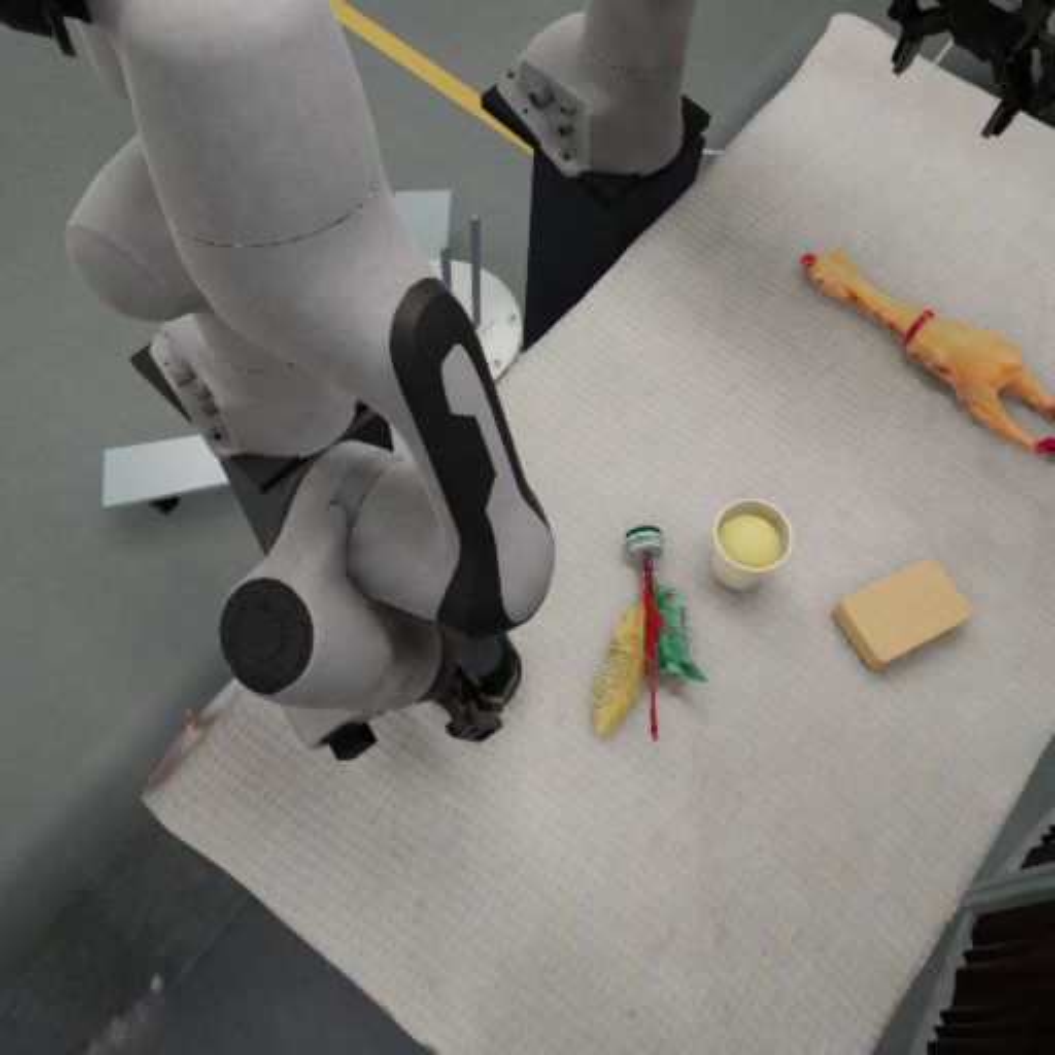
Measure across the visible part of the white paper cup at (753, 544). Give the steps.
True size ≈ 8.1 cm
Edge pixels: (753, 498), (753, 584)
Apparent size = 584 - 498 = 86 px
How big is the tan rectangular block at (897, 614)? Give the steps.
True size ≈ 11.2 cm
Edge pixels: (849, 639), (955, 586)
Apparent size = √((955 - 849)² + (639 - 586)²) = 119 px
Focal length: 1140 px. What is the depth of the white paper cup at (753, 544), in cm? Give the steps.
Distance = focal length × true size / apparent size = 1140 × 8.1 / 86 = 107.4 cm
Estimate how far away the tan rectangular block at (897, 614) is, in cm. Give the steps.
Distance = focal length × true size / apparent size = 1140 × 11.2 / 119 = 107.3 cm
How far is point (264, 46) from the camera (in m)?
0.475
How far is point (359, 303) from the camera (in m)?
0.562
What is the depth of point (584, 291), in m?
1.466
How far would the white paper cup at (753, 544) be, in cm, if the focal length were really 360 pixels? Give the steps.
Distance = focal length × true size / apparent size = 360 × 8.1 / 86 = 33.9 cm
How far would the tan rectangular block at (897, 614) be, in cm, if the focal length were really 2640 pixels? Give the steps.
Distance = focal length × true size / apparent size = 2640 × 11.2 / 119 = 248.5 cm
